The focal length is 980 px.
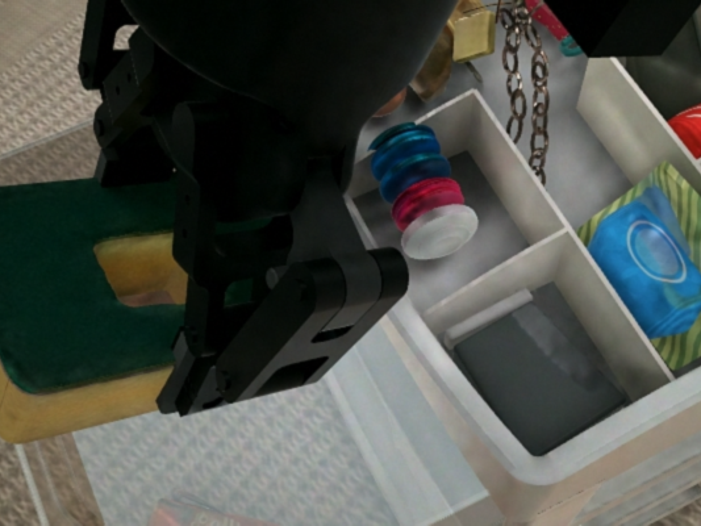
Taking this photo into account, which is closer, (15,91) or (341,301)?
(341,301)

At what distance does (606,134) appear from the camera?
34.3 centimetres

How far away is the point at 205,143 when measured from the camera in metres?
0.223

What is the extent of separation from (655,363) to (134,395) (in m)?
0.147

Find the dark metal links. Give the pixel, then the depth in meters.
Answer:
(520,117), 0.319 meters

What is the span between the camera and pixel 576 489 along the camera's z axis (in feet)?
0.937

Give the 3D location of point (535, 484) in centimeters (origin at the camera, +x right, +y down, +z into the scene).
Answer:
(5.1, 6.1, 26.8)

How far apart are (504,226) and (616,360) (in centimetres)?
6.2

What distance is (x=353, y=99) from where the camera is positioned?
203 millimetres

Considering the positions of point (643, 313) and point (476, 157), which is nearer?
point (643, 313)

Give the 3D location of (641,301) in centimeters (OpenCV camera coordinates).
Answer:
(8.8, 1.2, 29.4)

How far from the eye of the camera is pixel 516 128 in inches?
13.95

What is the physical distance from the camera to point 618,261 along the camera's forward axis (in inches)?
11.80

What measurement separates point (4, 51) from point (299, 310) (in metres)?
0.490

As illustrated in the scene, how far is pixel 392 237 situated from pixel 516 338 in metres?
0.060

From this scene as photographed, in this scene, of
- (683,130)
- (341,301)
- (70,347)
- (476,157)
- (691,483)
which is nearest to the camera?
(341,301)

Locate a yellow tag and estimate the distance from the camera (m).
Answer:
(483, 32), 0.343 m

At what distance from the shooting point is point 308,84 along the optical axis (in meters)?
0.195

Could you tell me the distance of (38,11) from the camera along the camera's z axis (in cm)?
64.4
